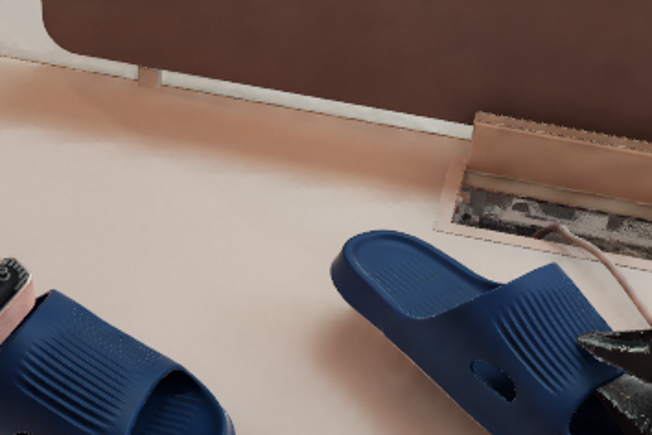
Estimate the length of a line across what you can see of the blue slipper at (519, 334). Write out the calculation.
Actual span ≈ 11.1 cm
Endpoints: (456, 403), (570, 280)
Span in pixels = sqrt((570 - 456)^2 + (403 - 280)^2) = 168 px
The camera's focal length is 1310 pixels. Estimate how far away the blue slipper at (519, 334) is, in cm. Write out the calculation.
Distance from the camera = focal length * actual span / span in pixels = 1310 * 11.1 / 168 = 86.6 cm
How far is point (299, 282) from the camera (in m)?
1.016
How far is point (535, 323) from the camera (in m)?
0.835
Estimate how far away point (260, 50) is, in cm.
119.5
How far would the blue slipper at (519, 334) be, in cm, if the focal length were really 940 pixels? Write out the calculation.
Distance from the camera = focal length * actual span / span in pixels = 940 * 11.1 / 168 = 62.1 cm
